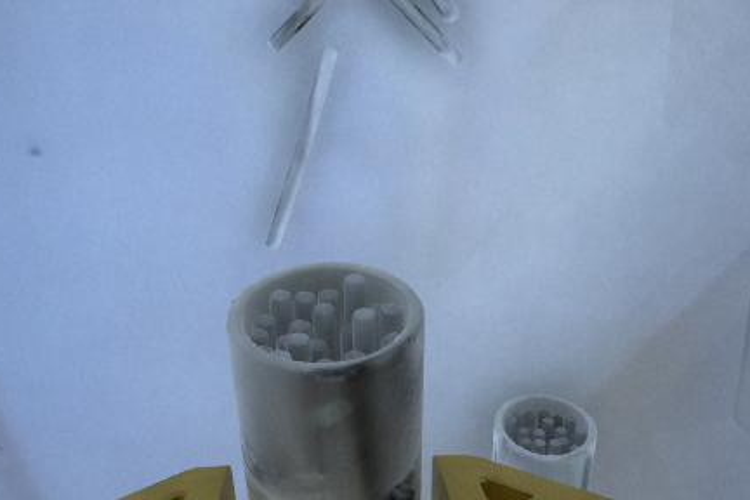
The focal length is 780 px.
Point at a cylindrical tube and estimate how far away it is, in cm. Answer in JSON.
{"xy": [311, 388], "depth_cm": 7.2}
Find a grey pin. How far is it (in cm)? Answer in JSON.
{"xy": [294, 28], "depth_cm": 12.3}
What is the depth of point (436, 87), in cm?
13.5
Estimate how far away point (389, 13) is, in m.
0.127
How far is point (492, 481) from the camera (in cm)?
8.3
